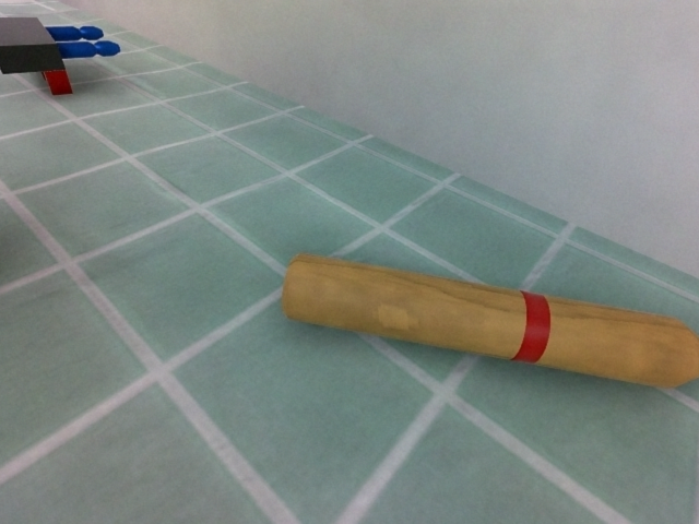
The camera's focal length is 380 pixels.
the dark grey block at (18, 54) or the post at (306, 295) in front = post
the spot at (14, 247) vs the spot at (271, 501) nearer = spot at (271, 501)
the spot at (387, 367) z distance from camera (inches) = 3.4
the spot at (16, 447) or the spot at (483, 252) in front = spot at (16, 447)
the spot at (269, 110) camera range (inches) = 7.7
